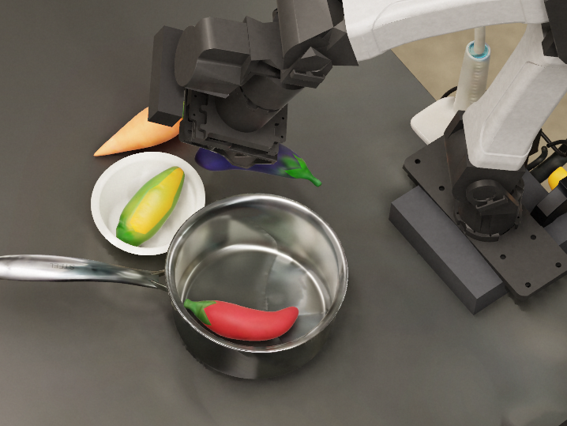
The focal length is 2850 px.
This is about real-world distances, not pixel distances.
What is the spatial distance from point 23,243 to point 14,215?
0.035m

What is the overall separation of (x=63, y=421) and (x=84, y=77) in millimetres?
412

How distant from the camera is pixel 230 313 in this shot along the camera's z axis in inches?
112.36

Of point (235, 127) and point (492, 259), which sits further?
point (492, 259)

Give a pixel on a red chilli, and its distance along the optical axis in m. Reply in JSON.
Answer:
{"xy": [267, 324], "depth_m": 2.856}

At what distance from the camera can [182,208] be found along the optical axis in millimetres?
2930

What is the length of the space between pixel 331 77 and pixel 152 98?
1.395 feet

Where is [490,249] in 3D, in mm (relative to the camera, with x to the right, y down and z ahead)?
(210, 37, 2897)

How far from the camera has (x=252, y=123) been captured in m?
2.696

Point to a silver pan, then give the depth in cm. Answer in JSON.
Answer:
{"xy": [306, 262], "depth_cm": 292.2}

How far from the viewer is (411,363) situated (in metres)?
2.874

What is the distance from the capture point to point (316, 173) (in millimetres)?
2986

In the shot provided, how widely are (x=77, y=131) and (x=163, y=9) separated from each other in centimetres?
18.2

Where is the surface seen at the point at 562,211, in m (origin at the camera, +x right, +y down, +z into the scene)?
(0.286, -0.002, 2.922)

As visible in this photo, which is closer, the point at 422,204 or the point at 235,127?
the point at 235,127

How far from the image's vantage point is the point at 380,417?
9.320 ft

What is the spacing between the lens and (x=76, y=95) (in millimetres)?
3023

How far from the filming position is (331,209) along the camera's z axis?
296.4cm
